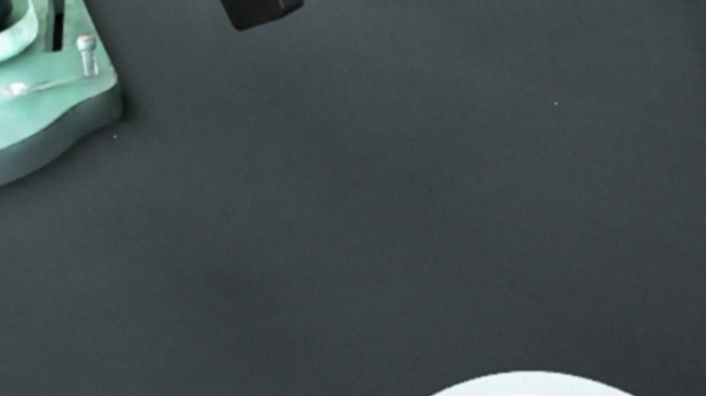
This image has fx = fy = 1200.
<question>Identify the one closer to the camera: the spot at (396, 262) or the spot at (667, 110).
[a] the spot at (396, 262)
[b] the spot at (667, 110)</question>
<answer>a</answer>
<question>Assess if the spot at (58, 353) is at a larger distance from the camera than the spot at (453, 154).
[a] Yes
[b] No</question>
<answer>b</answer>
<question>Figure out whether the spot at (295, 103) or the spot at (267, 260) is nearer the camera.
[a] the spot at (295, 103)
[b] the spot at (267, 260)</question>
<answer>b</answer>
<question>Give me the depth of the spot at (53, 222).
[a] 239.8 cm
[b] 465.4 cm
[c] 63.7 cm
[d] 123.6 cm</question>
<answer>c</answer>
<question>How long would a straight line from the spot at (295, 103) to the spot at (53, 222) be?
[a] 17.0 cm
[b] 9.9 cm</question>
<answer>a</answer>
